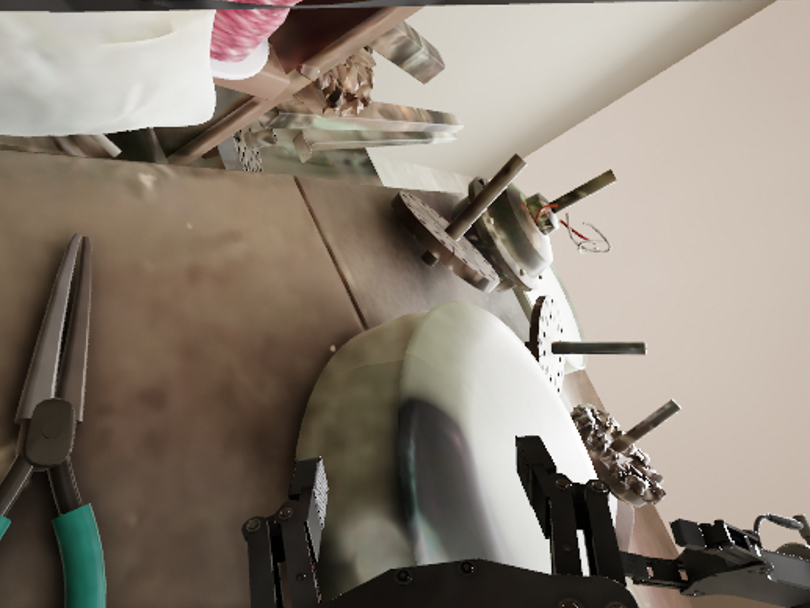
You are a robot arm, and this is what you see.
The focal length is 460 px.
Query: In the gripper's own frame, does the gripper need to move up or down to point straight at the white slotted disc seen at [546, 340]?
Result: down
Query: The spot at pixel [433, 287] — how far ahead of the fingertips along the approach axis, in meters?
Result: approx. 0.300m
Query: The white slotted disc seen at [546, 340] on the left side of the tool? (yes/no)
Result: no
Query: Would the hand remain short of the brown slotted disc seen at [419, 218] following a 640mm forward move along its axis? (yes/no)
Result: no
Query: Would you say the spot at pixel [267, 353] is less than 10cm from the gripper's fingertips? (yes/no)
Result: no
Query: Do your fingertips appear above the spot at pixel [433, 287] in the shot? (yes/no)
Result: no
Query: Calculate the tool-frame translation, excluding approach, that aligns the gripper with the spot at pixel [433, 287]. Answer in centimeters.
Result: right: 4.3cm, down: 4.5cm
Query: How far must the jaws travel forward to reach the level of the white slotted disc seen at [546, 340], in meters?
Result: approx. 0.354m
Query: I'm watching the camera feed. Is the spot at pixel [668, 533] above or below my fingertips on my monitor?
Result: below
